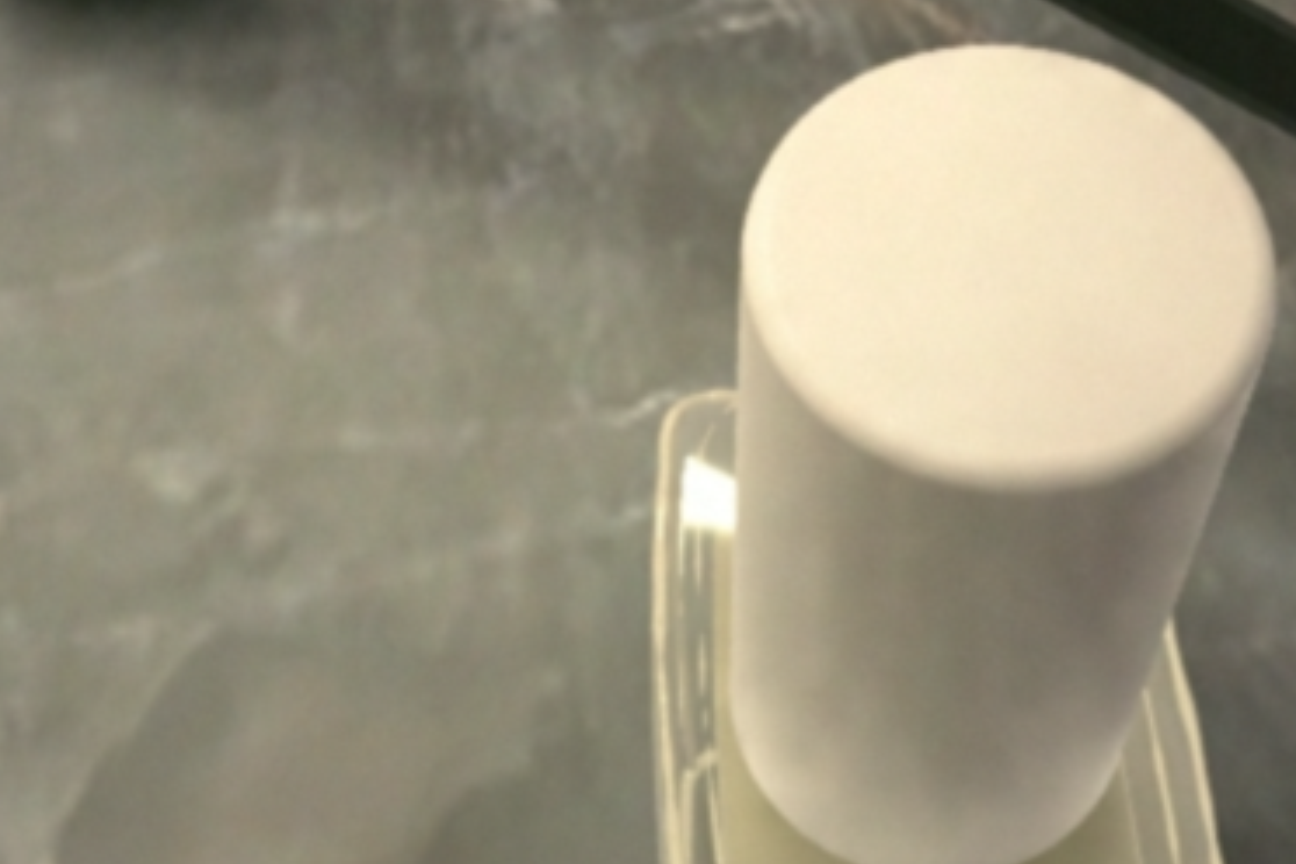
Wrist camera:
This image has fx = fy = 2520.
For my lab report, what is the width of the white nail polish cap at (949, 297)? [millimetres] The white nail polish cap at (949, 297): about 15 mm.
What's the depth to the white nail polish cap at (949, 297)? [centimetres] 7.1 cm.
